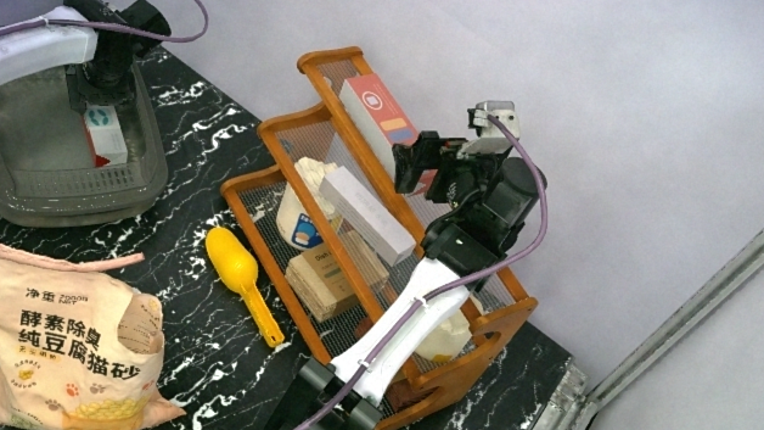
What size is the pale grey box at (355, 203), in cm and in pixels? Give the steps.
True size ≈ 17.5 cm
Edge pixels: (327, 173), (406, 256)
Apparent size = √((406 - 327)² + (256 - 173)²) = 115 px
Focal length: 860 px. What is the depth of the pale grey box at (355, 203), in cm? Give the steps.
Depth = focal length · true size / apparent size = 860 · 17.5 / 115 = 130.9 cm
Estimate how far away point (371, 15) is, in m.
1.33
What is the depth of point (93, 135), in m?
1.35
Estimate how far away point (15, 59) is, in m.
1.05
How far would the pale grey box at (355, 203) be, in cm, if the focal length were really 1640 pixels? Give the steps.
Depth = focal length · true size / apparent size = 1640 · 17.5 / 115 = 249.6 cm
